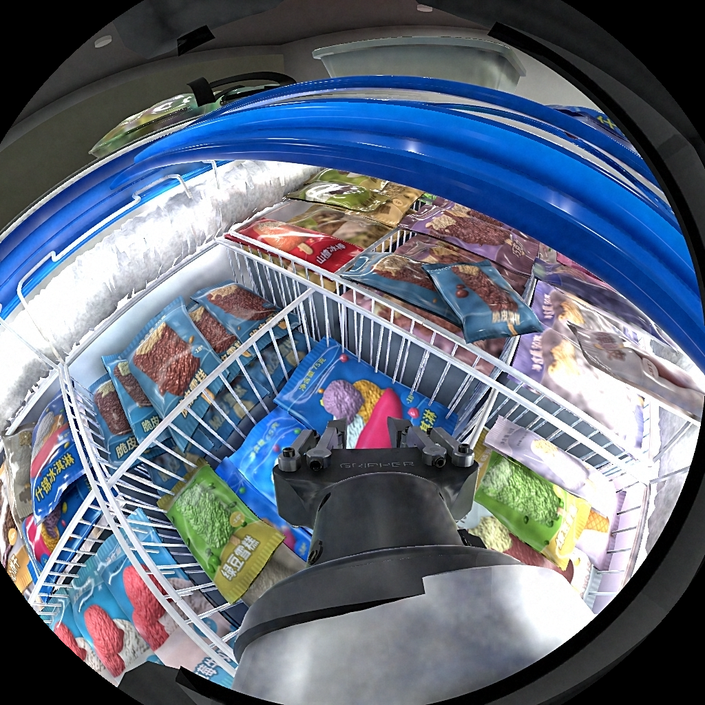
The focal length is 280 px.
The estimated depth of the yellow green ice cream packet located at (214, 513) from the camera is 7.6 in.
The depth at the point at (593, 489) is 5.9 in.
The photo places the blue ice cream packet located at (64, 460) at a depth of 5.6 in.
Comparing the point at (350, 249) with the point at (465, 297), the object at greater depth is the point at (350, 249).
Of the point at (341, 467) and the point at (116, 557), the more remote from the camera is the point at (116, 557).
